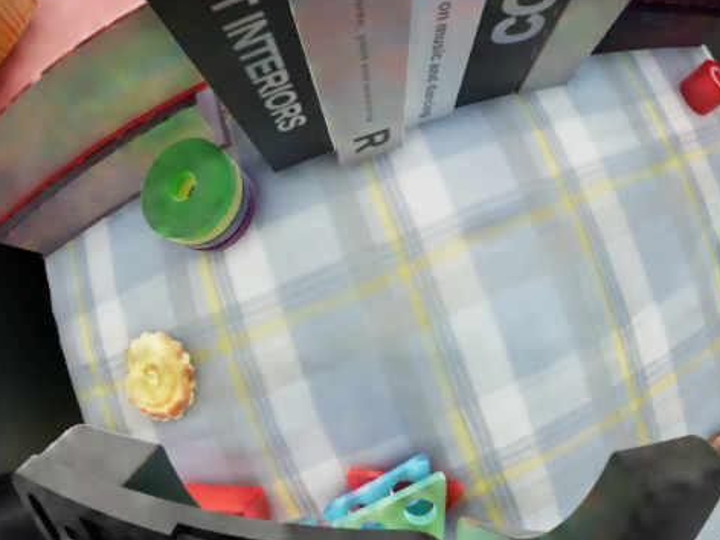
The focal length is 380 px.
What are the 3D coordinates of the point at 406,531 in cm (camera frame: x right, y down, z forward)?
(0.4, 2.7, 3.3)

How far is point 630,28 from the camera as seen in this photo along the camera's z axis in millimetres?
146

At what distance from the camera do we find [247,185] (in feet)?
0.549

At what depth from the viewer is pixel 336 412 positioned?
161 mm

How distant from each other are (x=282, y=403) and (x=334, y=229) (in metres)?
0.082

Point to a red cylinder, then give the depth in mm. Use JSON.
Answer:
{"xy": [708, 75], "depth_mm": 139}

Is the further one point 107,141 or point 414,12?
point 107,141

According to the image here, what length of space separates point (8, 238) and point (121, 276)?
0.251 feet

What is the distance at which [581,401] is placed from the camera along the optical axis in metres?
0.152

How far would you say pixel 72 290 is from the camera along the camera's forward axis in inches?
7.08

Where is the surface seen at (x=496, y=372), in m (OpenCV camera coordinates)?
(0.060, 0.046, 0.157)

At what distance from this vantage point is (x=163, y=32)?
0.104 metres

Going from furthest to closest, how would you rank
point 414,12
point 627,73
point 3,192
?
point 627,73, point 3,192, point 414,12

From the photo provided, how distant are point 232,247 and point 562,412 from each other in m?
0.173

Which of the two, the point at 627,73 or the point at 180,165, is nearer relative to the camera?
the point at 180,165

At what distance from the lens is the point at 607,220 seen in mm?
162

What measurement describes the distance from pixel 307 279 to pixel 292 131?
0.210 ft

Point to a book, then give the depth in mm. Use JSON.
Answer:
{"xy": [340, 41], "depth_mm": 91}

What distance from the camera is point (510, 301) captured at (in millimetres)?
161
